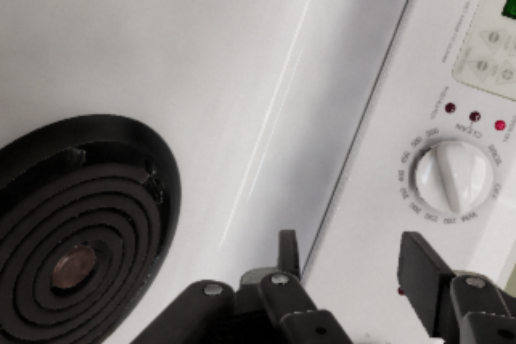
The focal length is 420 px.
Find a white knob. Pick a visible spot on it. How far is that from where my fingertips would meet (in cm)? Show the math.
Where the fingertips would meet: at (345, 252), depth ≈ 16.5 cm
White knob: at (455, 176), depth ≈ 27.0 cm
Ahead = object depth - fingertip depth = 27.0 - 16.5 = 10.5 cm
Right of the fingertips ≈ 9.2 cm
Down from the fingertips ≈ -2.6 cm
Straight-line distance = sqrt(ahead^2 + right^2 + down^2) = sqrt(10.5^2 + 9.2^2 + (-2.6)^2) = 14.2 cm
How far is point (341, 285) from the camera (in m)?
0.31
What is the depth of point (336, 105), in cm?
37.5
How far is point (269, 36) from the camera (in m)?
0.36
